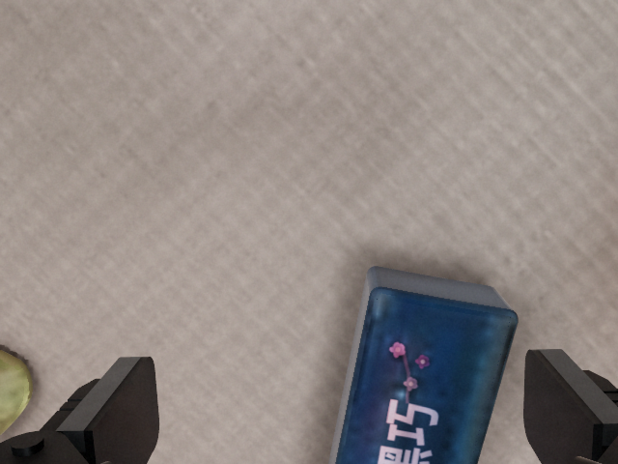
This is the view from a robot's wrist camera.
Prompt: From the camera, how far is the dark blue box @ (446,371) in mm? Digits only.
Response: 236

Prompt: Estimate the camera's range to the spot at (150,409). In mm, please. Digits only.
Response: 141

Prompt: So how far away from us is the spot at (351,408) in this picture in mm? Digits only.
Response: 243

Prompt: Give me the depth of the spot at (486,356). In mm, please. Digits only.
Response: 234

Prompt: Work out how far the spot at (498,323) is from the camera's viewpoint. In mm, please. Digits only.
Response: 231

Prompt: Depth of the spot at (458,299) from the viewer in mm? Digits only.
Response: 236

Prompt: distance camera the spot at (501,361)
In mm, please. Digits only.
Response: 234

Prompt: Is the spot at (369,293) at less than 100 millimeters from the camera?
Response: Nope

